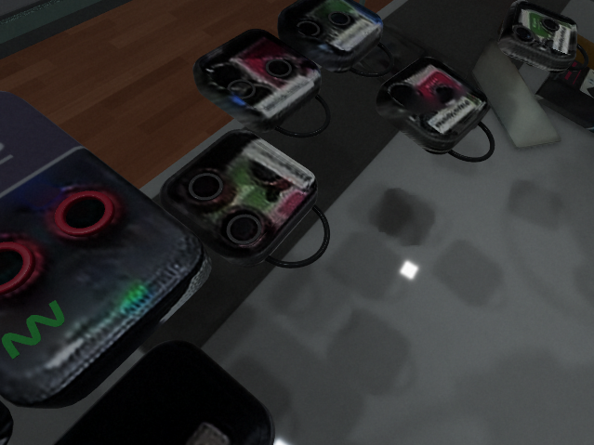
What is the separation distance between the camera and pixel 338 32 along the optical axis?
18.7cm

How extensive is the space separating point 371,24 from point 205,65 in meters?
0.091

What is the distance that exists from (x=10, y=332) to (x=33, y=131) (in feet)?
0.230

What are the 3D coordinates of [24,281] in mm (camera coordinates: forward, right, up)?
(119, -74, -16)

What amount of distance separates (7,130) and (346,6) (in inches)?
6.38

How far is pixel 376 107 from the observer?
174 millimetres

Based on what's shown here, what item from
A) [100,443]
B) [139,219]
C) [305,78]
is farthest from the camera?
[305,78]

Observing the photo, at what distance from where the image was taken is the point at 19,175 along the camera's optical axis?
13.6cm

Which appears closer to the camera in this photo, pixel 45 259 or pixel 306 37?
pixel 45 259

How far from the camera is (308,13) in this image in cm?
19.3

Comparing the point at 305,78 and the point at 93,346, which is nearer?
the point at 93,346

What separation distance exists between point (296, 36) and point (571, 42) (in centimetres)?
16.9

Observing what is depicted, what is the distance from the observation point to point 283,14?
189mm

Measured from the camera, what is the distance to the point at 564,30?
0.199 metres

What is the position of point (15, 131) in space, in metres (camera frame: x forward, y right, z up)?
(0.144, -0.093, 0.032)

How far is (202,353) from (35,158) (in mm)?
87

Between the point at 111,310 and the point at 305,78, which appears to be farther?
the point at 305,78

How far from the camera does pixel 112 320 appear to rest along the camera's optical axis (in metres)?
0.114

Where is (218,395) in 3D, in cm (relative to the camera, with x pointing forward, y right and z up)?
(11.0, -2.1, -5.0)

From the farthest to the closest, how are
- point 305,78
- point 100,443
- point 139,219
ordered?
point 305,78, point 139,219, point 100,443

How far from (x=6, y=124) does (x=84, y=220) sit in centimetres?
4.9

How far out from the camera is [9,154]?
140 millimetres

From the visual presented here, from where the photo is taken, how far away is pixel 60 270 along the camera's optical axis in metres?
0.121
